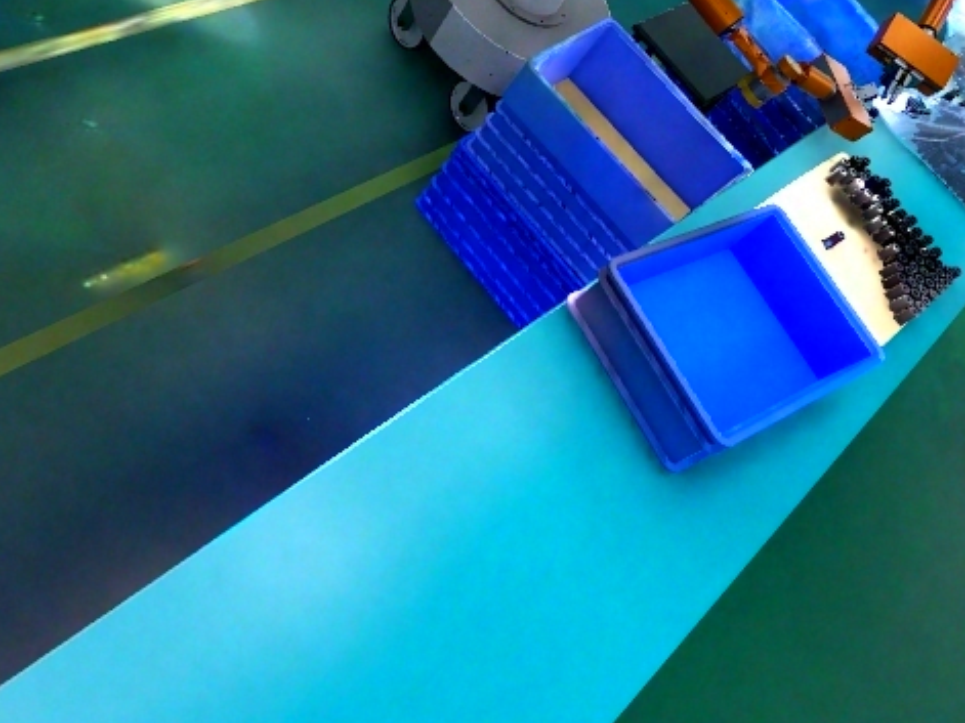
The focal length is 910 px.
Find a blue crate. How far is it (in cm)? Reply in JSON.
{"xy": [621, 211], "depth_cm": 190.4}
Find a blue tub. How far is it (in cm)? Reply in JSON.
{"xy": [773, 336], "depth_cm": 143.5}
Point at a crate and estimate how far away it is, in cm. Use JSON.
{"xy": [531, 285], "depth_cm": 218.9}
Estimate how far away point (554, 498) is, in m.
1.150
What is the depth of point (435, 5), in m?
2.324
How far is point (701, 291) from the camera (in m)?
1.423
